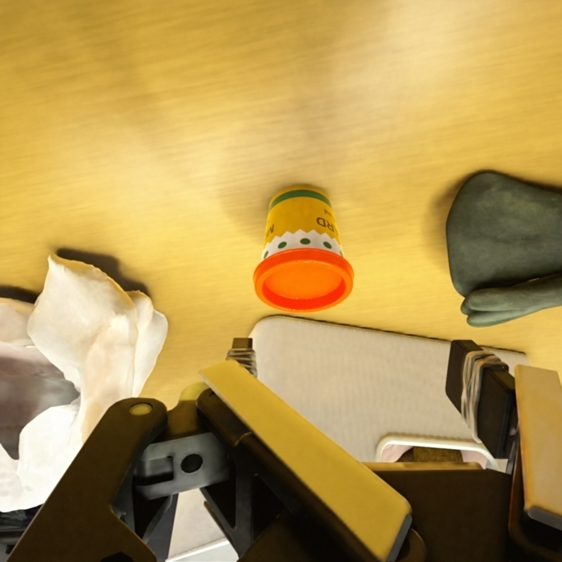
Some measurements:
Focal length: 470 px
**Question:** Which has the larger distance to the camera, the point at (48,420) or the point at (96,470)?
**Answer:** The point at (48,420)

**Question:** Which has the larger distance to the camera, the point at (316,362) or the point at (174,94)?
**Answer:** The point at (316,362)

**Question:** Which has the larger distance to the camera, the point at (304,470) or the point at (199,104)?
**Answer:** The point at (199,104)

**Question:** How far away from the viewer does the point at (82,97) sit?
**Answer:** 20.6 cm

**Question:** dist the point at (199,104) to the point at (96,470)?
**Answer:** 16.8 cm

